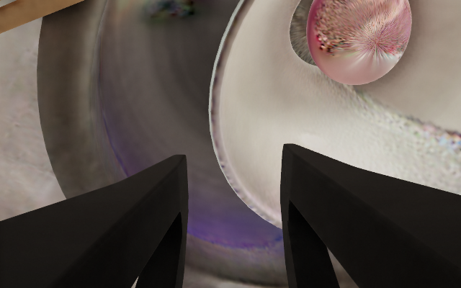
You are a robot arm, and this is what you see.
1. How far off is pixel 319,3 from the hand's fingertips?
approximately 10 cm
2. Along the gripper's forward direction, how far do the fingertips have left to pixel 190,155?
approximately 10 cm
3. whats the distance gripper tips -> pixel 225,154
approximately 4 cm
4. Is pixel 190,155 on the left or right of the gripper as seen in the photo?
left
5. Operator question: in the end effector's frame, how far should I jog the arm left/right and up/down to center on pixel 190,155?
left by 2 cm, down by 5 cm
